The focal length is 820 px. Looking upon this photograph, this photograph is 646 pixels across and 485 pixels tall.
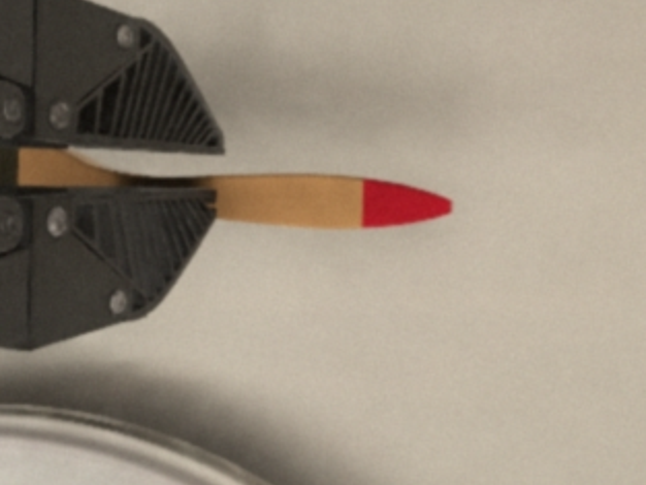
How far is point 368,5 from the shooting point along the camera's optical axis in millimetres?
222

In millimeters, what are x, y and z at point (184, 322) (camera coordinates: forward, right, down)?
(244, -38, 23)

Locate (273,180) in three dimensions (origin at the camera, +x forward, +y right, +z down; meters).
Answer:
(0.193, -0.011, -0.014)

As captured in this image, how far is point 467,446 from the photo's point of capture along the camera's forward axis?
0.732 feet

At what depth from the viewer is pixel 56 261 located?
0.141 meters

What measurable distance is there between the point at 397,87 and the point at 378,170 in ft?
0.075

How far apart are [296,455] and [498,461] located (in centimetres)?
5.7

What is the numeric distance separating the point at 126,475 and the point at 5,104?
0.443 ft

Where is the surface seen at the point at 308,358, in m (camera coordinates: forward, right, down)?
(0.234, -0.003, 0.032)

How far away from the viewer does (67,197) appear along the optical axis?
14.2cm

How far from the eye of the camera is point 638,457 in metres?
0.210

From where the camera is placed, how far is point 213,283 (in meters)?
0.241

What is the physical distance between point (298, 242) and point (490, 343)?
0.196 feet

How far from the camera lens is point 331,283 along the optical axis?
231mm

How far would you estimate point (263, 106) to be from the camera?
0.764 ft

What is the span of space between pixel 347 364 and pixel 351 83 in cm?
7.7

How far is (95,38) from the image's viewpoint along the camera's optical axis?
0.147 meters
